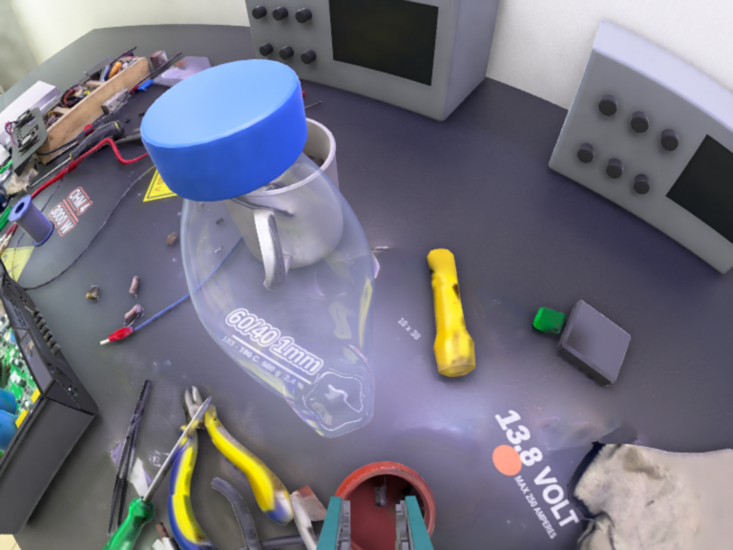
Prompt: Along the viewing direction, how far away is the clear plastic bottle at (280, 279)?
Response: 6.7 centimeters

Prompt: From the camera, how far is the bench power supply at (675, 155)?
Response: 24.0 centimeters

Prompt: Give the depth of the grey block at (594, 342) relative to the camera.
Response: 23.2 centimeters

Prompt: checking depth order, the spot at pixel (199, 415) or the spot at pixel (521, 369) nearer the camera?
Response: the spot at pixel (199, 415)

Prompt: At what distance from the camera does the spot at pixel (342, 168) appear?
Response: 35.1 centimeters

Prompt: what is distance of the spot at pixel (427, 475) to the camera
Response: 20.4 centimeters

